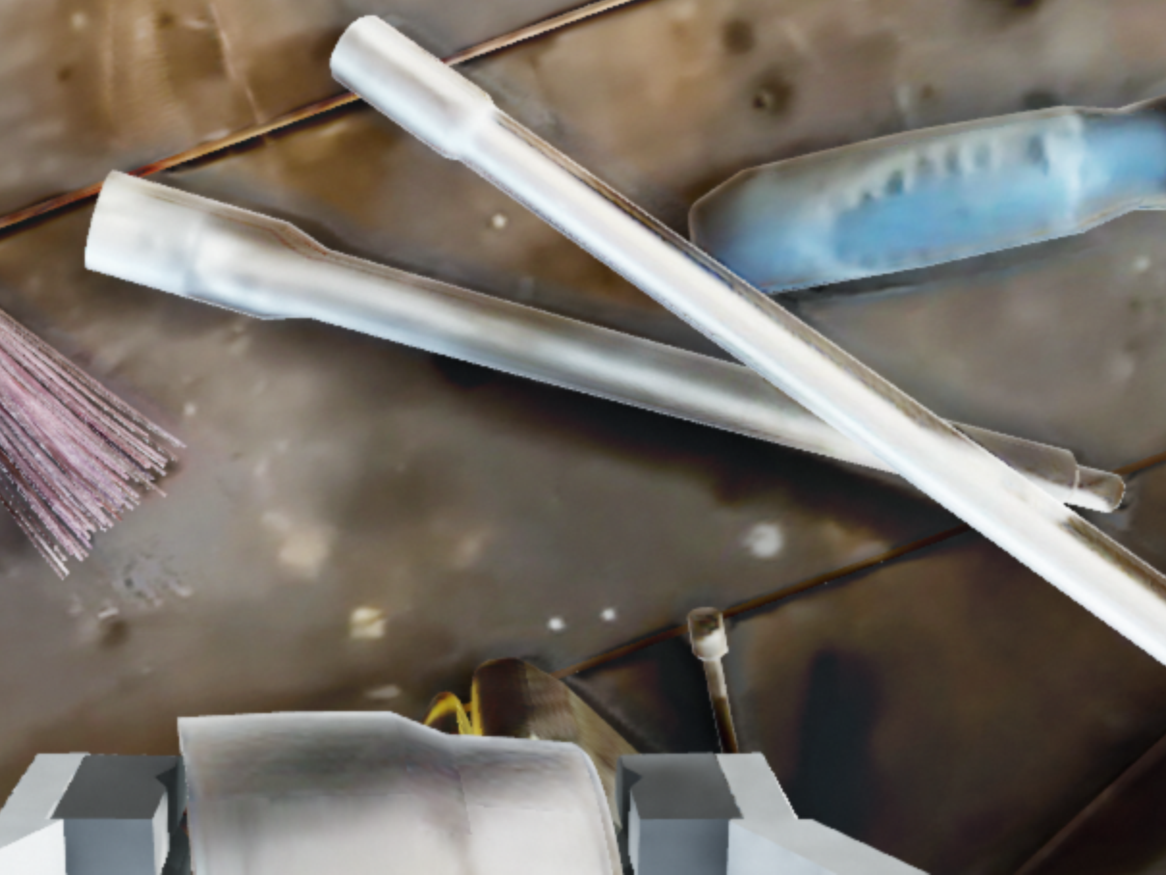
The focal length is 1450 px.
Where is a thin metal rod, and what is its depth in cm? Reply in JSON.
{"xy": [704, 636], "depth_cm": 37.1}
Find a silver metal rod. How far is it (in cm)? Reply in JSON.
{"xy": [380, 78], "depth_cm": 33.9}
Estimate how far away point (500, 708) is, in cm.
34.2
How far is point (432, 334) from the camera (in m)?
0.35
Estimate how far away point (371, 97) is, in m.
0.34
